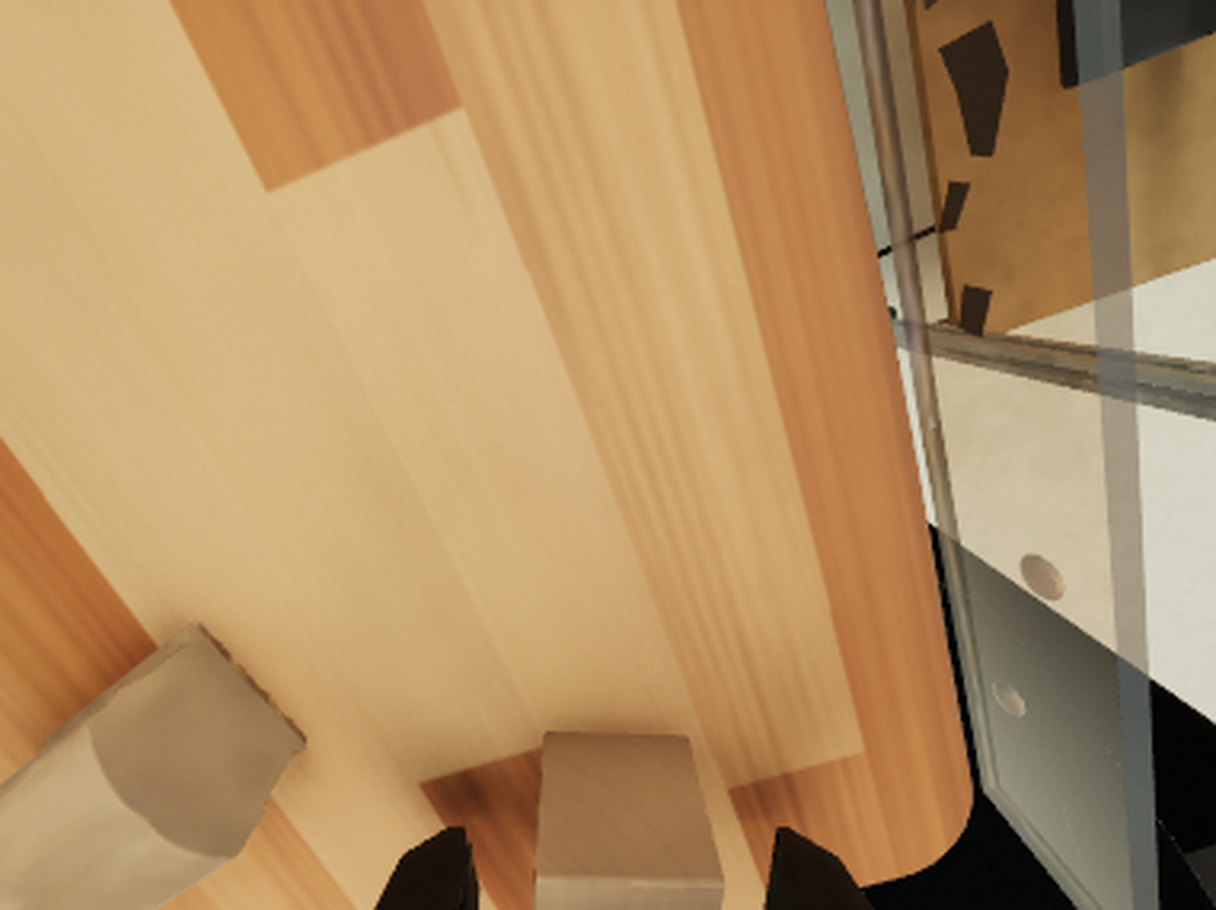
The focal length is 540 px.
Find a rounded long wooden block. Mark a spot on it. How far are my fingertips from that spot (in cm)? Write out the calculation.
Where the fingertips would meet: pixel (615, 870), depth ≈ 9.8 cm
Rounded long wooden block: pixel (129, 825), depth ≈ 8.0 cm
Forward = object depth - fingertip depth = 8.0 - 9.8 = -1.8 cm
Right of the fingertips ≈ -7.4 cm
Down from the fingertips ≈ -2.0 cm
Distance = sqrt(forward^2 + right^2 + down^2) = sqrt((-1.8)^2 + (-7.4)^2 + (-2.0)^2) = 7.9 cm
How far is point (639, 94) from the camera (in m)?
0.07
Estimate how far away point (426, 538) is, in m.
0.09
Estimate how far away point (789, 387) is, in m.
0.09
